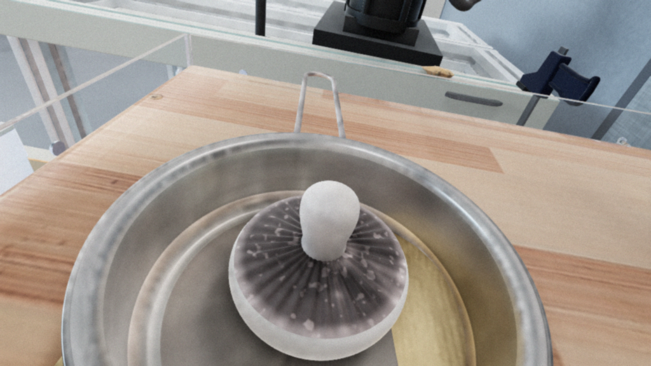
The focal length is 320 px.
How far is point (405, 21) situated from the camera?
14.25 inches

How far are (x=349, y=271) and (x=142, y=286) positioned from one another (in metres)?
0.05

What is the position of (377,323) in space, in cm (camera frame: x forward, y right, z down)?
(6.8, 1.1, 3.0)

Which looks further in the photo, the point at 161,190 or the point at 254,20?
the point at 254,20

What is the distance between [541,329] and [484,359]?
1.8 cm

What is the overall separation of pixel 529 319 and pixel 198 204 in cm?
9.2

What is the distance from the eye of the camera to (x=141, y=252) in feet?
0.26

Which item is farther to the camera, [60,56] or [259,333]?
[60,56]

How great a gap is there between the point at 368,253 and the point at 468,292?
36 mm

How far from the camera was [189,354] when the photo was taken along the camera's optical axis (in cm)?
7.7

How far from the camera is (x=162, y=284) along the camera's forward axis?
0.09 meters

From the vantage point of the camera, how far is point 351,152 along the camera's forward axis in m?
0.11

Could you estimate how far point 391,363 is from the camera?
8.3 centimetres

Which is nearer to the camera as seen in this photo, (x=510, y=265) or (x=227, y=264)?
(x=510, y=265)

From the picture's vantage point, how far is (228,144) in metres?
0.10

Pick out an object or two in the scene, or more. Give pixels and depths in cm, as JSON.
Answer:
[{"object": "toy mushroom", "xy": [308, 244], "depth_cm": 7.3}]

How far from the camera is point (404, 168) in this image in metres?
0.11

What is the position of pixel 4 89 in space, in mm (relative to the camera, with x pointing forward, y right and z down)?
(1164, -1171, -339)
